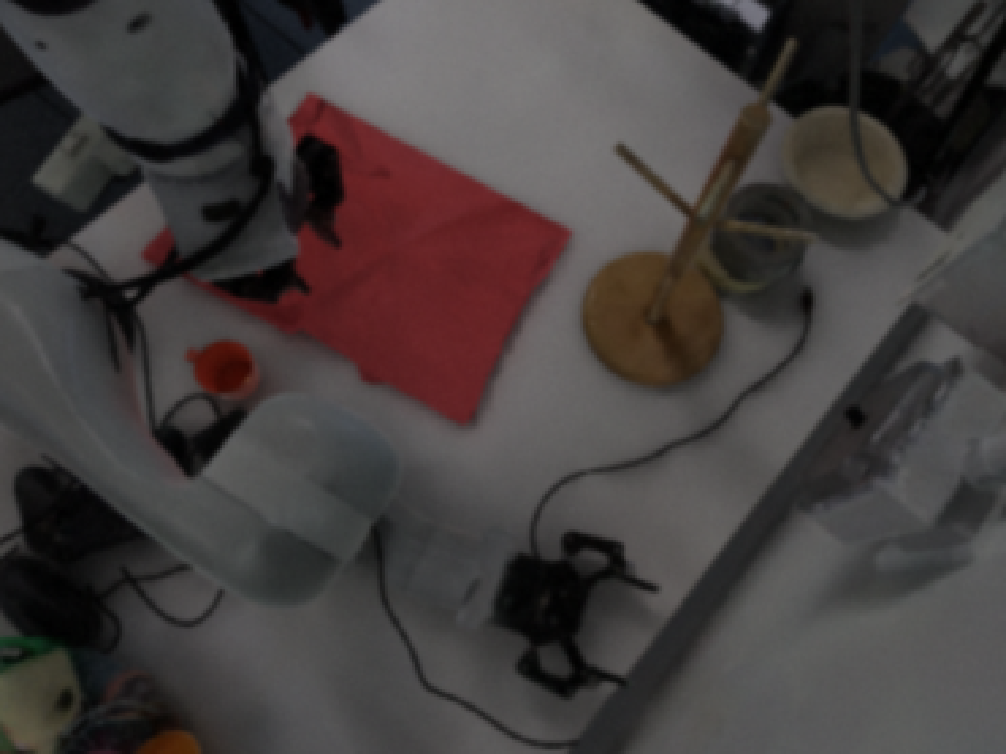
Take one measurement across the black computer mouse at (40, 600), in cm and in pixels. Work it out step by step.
Actual size ≈ 11.2 cm
Edges: (4, 564), (85, 645)
Size in pixels = √((85 - 4)² + (645 - 564)²) = 115 px
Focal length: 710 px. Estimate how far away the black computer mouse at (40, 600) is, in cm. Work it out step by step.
Distance = focal length × actual size / size in pixels = 710 × 11.2 / 115 = 69.1 cm
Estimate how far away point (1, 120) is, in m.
1.614
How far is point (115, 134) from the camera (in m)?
0.373
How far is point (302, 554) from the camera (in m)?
0.348
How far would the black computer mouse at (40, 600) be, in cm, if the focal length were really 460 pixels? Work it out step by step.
Distance = focal length × actual size / size in pixels = 460 × 11.2 / 115 = 44.8 cm
